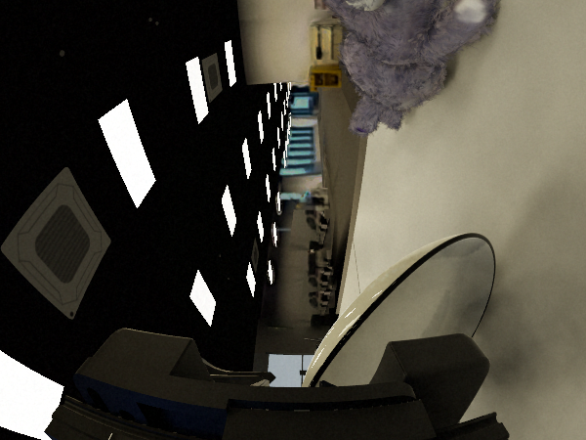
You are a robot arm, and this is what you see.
how much do we shift the wrist sideways to center the fingers on the purple plush toy at column 397, row 76
Answer in centimeters.
Answer: 9.9 cm to the right
How far forward must the end effector still travel before its fingertips come level with the purple plush toy at column 397, row 76, in centimeters?
Answer: 14.6 cm
In the end effector's frame, what's the up/down move from the current aim to the purple plush toy at column 397, row 76, in centimeters?
Answer: 20.6 cm up
